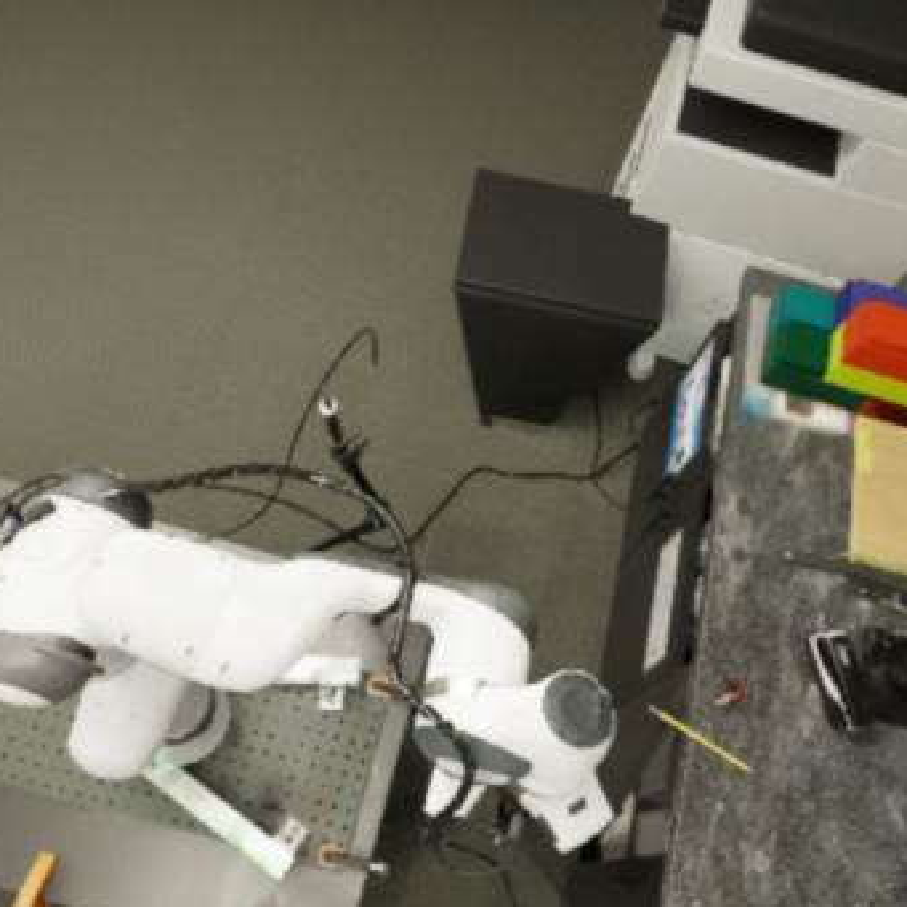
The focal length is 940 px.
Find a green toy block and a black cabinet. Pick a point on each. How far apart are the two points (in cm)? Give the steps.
Green toy block: pixel (799, 349), depth ~ 173.1 cm
Black cabinet: pixel (676, 440), depth ~ 215.1 cm
Gap across the image ~ 20.5 cm
Depth gap = 215.1 - 173.1 = 42.0 cm
Straight-line distance = sqrt(gap across the image**2 + depth gap**2) = sqrt(20.5**2 + 42.0**2) = 46.7 cm
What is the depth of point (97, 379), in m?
2.58
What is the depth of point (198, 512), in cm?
245.4
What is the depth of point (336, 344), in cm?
271.7
